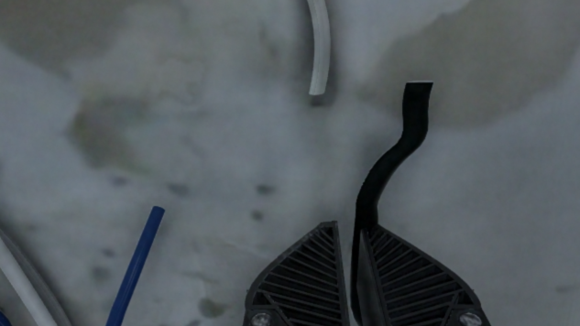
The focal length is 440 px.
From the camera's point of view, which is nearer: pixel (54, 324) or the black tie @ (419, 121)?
the black tie @ (419, 121)
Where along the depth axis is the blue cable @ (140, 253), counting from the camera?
146 millimetres
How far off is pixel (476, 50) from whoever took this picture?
144 millimetres
